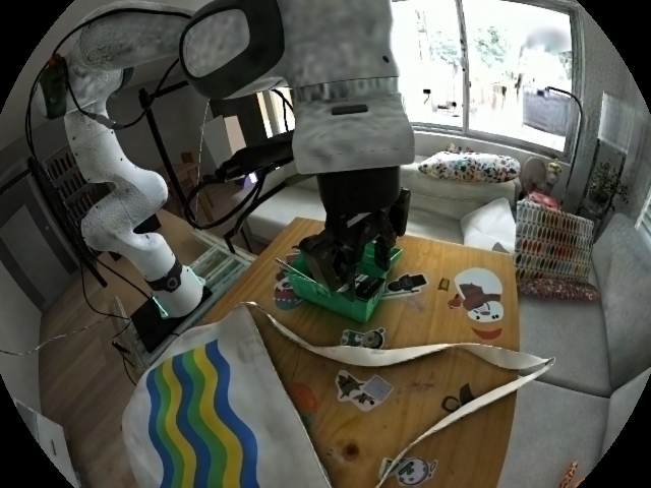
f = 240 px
The distance from the patterned pillow near [465, 162] to the point at [547, 226] is 69.6 centimetres.
Of the point at [238, 29] and the patterned cushion near [547, 245], the more remote from the camera is the patterned cushion near [547, 245].
Of the brown cushion near [533, 183] and the white tote bag near [224, 381], the more distant from the viewpoint is the brown cushion.
The point at [547, 226] lies at roughly 77.0 centimetres from the camera.
The z-distance from the camera to the patterned pillow near [465, 162] is 129.5 centimetres.
The point at [496, 321] appears at a camera distance of 28.5 centimetres.
